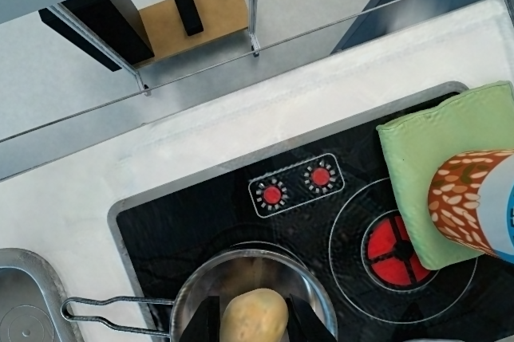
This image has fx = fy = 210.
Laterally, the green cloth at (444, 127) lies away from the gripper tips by 12.9 cm right.
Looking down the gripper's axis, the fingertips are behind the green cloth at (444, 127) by 1.1 cm.
